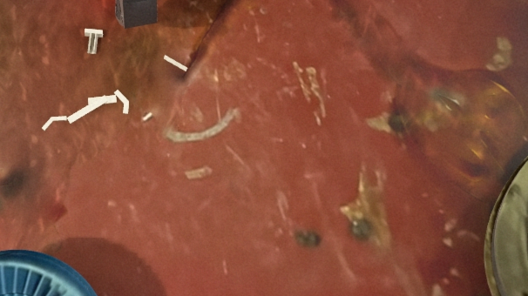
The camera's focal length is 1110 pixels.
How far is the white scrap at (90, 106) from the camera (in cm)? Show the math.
Actual size ≈ 3.5 cm
Opposite edges: (68, 120), (106, 98)
Size in the image = √((106 − 68)² + (120 − 98)²) = 44 px
Depth = focal length × actual size / size in the image = 1110 × 3.5 / 44 = 88.3 cm
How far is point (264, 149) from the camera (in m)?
0.887
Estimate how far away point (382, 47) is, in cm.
92.1
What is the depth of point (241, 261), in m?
0.858
